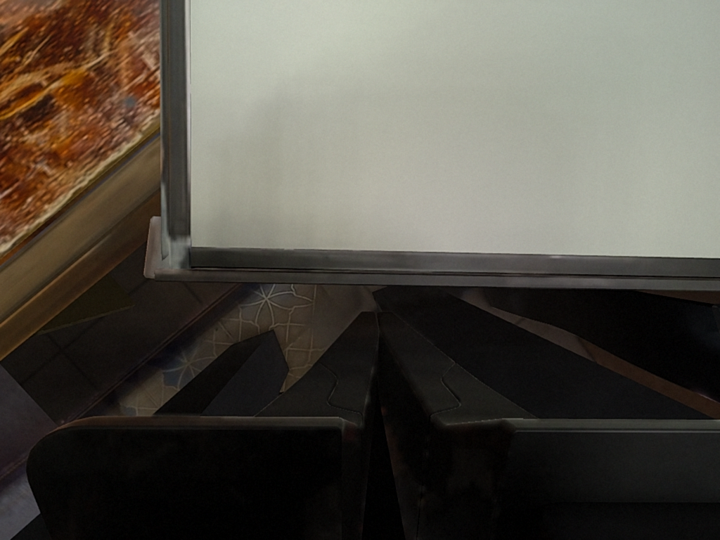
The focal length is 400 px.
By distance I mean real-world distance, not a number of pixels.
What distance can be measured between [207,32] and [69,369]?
1502mm

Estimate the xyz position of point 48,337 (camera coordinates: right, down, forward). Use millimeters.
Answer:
(-962, 210, 1239)

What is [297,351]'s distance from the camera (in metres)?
1.27

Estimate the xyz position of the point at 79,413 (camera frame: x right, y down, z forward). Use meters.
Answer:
(-0.881, 0.451, 1.257)

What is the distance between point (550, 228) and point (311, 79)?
57 millimetres

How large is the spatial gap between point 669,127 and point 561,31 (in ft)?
0.10

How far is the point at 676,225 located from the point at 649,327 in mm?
607

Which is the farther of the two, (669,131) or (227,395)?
(227,395)

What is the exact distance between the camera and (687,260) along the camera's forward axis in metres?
0.08

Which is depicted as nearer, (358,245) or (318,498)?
(318,498)

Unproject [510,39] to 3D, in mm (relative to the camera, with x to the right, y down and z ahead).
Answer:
(30, -46, 80)

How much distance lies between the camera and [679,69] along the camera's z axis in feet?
0.27

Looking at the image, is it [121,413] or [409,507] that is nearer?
[409,507]

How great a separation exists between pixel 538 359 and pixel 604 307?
364 mm

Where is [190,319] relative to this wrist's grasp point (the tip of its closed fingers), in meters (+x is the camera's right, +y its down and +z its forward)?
(-0.532, 0.138, 1.140)

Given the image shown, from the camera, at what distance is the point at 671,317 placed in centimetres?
52.4

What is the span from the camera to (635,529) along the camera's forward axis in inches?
1.43

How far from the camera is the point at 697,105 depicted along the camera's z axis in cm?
8.2

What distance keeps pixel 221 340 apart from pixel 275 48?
128.0 centimetres

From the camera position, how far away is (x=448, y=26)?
0.261 ft

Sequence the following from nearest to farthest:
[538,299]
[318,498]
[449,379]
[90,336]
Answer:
[318,498] → [449,379] → [538,299] → [90,336]

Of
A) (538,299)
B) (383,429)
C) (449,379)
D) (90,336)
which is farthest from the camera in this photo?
(90,336)

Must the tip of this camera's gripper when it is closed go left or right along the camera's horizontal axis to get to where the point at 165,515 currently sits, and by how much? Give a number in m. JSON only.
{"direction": "left", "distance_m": 0.023}

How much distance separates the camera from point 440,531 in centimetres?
5.6

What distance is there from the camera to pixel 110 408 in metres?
1.26

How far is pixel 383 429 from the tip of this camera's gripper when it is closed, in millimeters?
1047

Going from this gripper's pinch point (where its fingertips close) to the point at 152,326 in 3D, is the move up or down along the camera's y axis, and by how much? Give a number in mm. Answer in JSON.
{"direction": "down", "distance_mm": 160}
